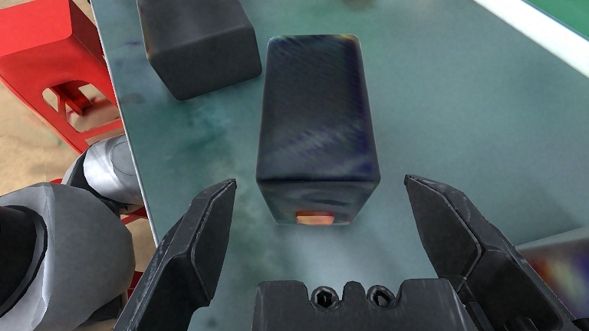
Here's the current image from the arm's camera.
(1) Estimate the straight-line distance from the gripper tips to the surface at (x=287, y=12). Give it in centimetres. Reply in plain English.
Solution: The surface at (x=287, y=12) is located 25.3 cm from the end effector's fingertips.
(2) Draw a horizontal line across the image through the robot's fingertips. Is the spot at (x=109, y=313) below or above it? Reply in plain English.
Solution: In the image, the spot at (x=109, y=313) is below the robot's fingertips.
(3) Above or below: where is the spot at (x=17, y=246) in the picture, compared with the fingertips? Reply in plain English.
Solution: The spot at (x=17, y=246) appears below the fingertips in the picture.
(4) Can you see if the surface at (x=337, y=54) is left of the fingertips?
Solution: Nope.
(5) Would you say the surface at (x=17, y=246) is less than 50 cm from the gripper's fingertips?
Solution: Yep.
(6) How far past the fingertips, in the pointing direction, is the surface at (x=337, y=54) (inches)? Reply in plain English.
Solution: The along-axis distance from the fingertips to the surface at (x=337, y=54) works out to 1.9 in.
